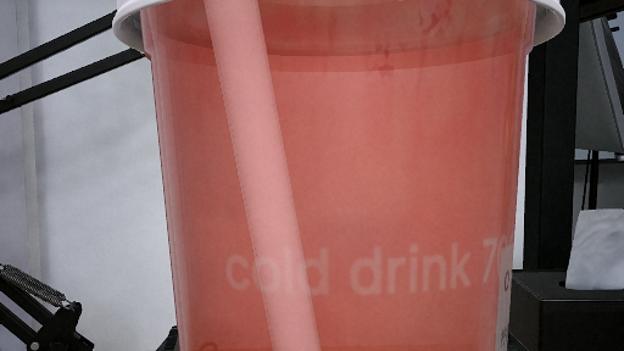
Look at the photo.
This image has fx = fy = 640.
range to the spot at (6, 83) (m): 0.618
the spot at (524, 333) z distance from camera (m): 0.596
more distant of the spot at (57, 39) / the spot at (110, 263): spot at (110, 263)
